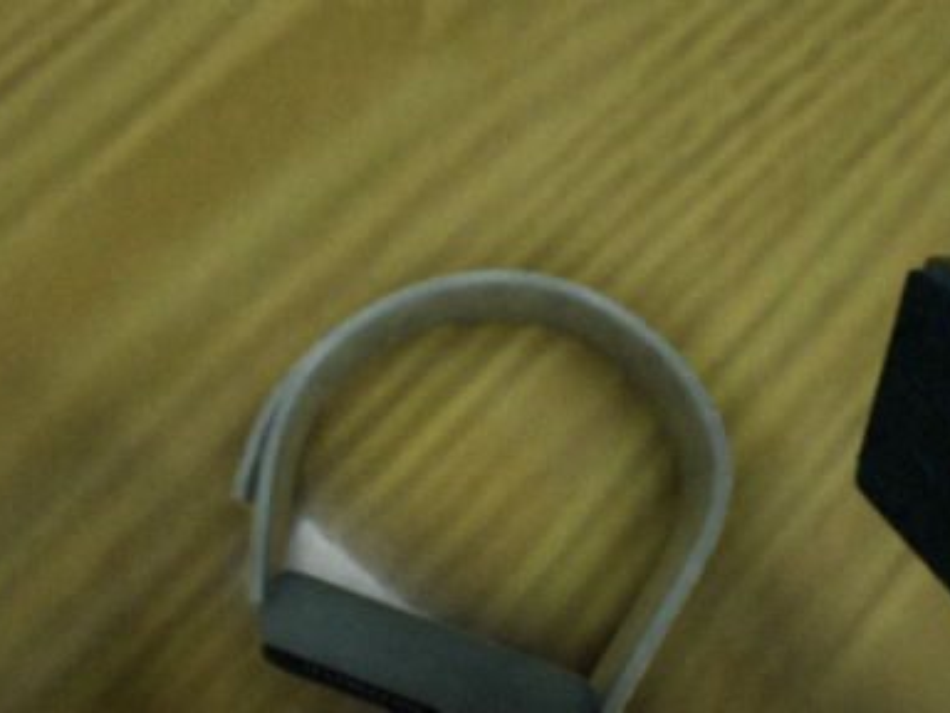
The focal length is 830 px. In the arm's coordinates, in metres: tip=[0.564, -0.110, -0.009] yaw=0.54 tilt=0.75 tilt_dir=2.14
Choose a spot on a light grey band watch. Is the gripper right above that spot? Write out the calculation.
Light grey band watch: pixel (352, 649)
Where the gripper would land: (410, 490)
Error right in the picture ≈ -0.008 m
Error up in the picture ≈ -0.023 m
Picture right, in the arm's axes = (cos(yaw), sin(yaw)) = (cos(0.54), sin(0.54)) = (0.858, 0.514)
Picture up, in the arm's axes = (-sin(yaw), cos(yaw)) = (-0.514, 0.858)
Move = error right * picture right + error up * picture up = -0.008 * (0.858, 0.514) + (-0.023) * (-0.514, 0.858) = (0.005, -0.024) m
Target = tip + move = (0.564, -0.110) + (0.005, -0.024) = (0.569, -0.134) m
Length of the move = sqrt(0.005^2 + (-0.024)^2) = 0.025 m
Lined up (within 0.02 m)? 0.025 >= 0.02, so no
